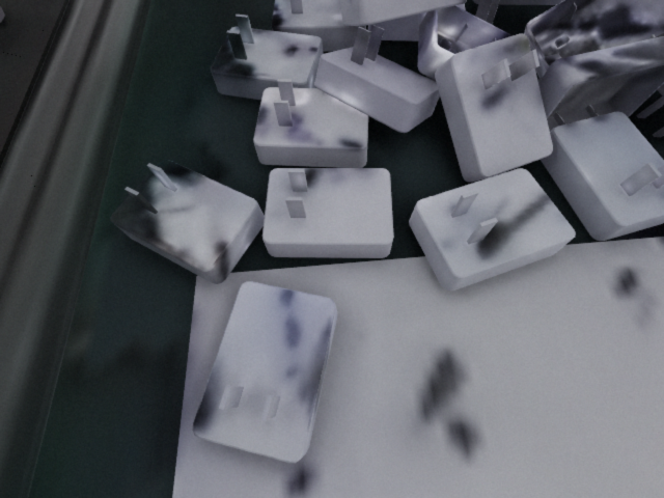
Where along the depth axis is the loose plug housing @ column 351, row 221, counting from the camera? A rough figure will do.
13cm.
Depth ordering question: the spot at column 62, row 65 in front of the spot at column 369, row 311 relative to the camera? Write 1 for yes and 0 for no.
0
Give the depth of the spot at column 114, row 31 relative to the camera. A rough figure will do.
21cm.
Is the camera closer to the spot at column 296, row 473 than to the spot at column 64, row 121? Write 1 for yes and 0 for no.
1
